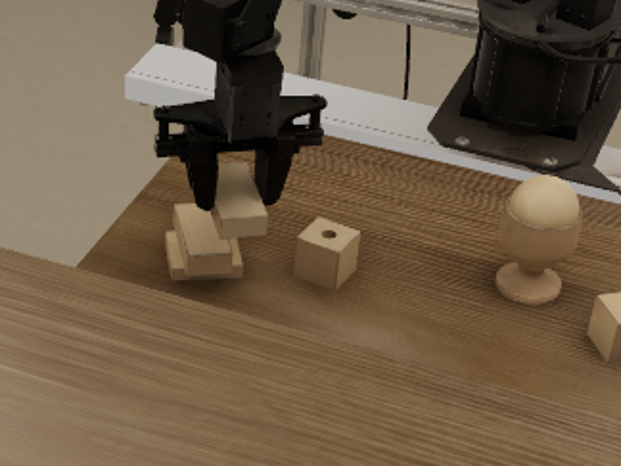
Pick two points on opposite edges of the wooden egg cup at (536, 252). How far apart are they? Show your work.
Real size ≈ 3.9 cm
Edge pixels: (502, 247), (567, 258)
Apparent size = √((567 − 502)² + (258 − 247)²) = 66 px
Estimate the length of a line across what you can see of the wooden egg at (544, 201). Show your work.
Real size ≈ 4.0 cm
Edge pixels: (510, 201), (578, 201)
Apparent size = 578 − 510 = 68 px
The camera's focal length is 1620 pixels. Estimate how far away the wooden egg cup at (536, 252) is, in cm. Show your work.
Distance = focal length × real size ÷ apparent size = 1620 × 3.9 ÷ 66 = 95.7 cm
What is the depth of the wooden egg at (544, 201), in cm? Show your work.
Distance = focal length × real size ÷ apparent size = 1620 × 4.0 ÷ 68 = 95.3 cm
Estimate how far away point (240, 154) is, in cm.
115.4
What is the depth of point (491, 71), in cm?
117.3
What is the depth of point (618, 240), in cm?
107.2
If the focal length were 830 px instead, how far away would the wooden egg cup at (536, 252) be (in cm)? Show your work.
Distance = focal length × real size ÷ apparent size = 830 × 3.9 ÷ 66 = 49.0 cm
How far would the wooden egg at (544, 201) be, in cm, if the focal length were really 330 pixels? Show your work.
Distance = focal length × real size ÷ apparent size = 330 × 4.0 ÷ 68 = 19.4 cm
